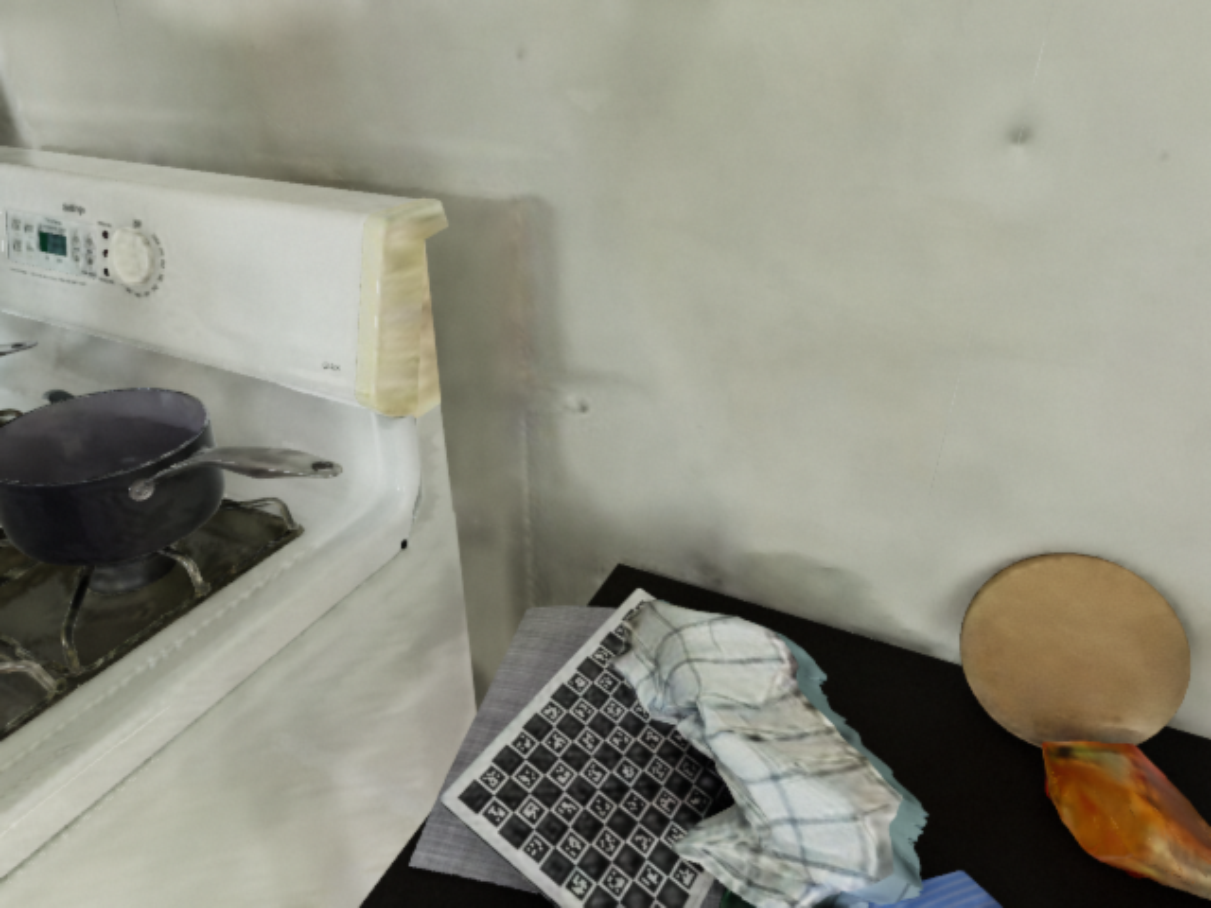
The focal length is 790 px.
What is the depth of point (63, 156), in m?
0.87
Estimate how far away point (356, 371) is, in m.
0.67
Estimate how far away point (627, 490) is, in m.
0.92
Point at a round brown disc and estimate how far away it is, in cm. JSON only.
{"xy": [1111, 655], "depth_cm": 70.3}
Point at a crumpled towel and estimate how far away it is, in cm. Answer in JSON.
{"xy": [729, 700], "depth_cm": 65.1}
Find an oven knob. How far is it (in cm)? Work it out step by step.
Location: (129, 265)
Edge pixels: (131, 229), (131, 285)
Apparent size = 285 − 229 = 56 px
True size ≈ 5.2 cm
Distance from the camera = focal length × true size ÷ apparent size = 790 × 5.2 ÷ 56 = 73.4 cm
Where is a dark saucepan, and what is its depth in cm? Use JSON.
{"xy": [59, 511], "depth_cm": 58.2}
